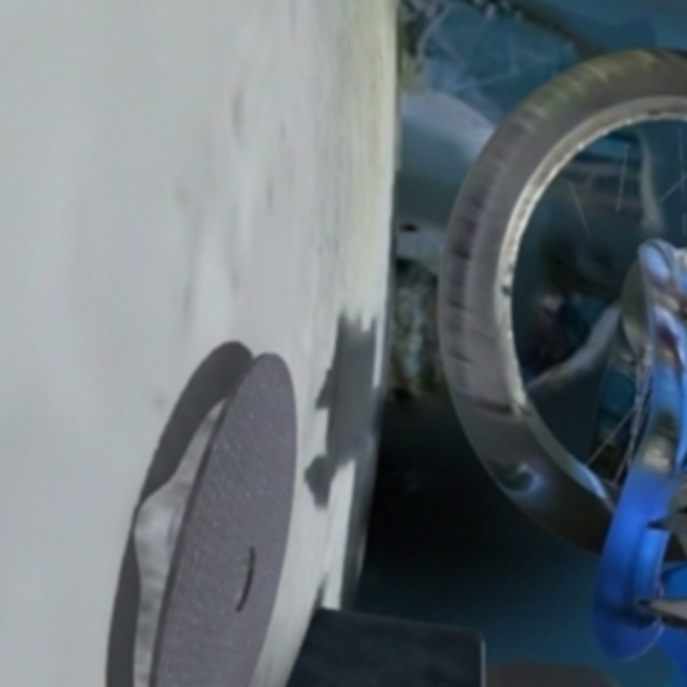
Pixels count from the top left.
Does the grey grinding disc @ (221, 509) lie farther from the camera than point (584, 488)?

Nope

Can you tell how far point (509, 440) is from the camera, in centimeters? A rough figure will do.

Close to 68 centimeters.

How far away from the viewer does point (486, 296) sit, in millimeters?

That's 673 millimeters.

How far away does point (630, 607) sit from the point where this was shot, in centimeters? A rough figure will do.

60 centimeters.

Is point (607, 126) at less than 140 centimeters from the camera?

Yep

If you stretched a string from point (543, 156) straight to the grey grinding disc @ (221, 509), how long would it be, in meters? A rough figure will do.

That's roughly 0.63 meters.

